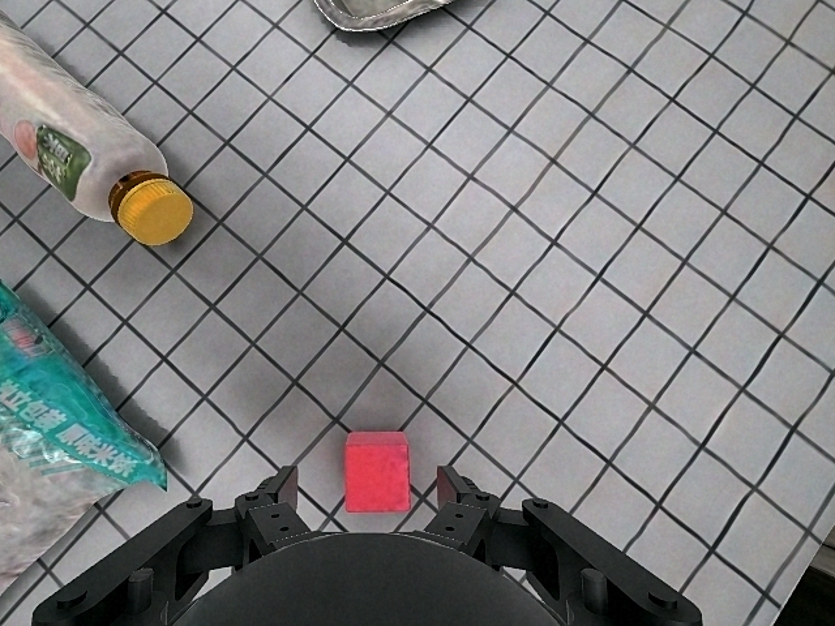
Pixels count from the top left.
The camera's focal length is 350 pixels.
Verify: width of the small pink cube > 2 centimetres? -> yes
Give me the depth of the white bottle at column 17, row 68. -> The depth is 20.2 centimetres.
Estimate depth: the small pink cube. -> Close to 19.2 centimetres.
